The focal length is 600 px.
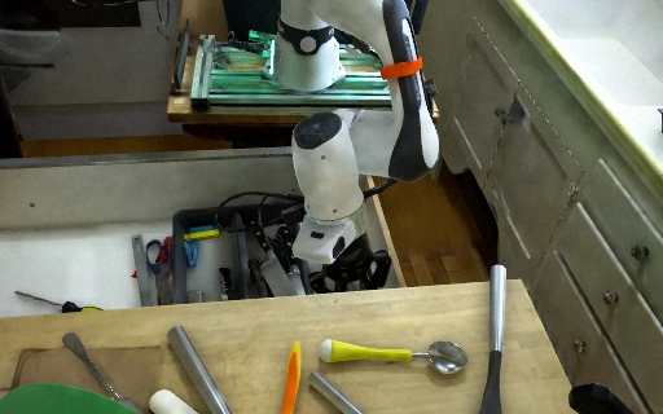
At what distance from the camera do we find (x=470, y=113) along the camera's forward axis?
1.99m

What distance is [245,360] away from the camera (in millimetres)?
745

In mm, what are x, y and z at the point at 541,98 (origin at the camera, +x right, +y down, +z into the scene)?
(540, -278, 1532)

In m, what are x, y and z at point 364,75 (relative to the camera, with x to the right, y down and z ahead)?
(0.077, -0.307, 1.392)

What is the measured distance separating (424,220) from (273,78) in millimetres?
1071

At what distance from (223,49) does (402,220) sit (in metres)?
1.04

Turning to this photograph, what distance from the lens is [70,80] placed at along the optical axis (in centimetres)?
221.0

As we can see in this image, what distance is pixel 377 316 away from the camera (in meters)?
0.81

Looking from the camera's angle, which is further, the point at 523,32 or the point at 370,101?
the point at 523,32

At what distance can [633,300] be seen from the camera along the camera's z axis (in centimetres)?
120.7

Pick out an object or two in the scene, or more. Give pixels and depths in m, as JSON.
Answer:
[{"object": "brown paper", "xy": [131, 369], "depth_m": 0.721}, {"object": "cabinet door", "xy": [526, 201], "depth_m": 1.655}, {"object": "kitchen drawer", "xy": [633, 223], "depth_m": 1.196}]

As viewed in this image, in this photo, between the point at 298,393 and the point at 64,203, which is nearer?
the point at 298,393

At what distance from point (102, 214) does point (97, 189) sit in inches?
2.48

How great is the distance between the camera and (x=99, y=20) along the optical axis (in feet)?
6.78

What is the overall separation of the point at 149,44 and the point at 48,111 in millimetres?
512

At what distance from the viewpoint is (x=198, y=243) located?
43.76 inches

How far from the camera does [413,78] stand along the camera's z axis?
2.621 ft

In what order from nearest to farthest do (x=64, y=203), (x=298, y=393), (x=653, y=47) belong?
(x=298, y=393)
(x=64, y=203)
(x=653, y=47)
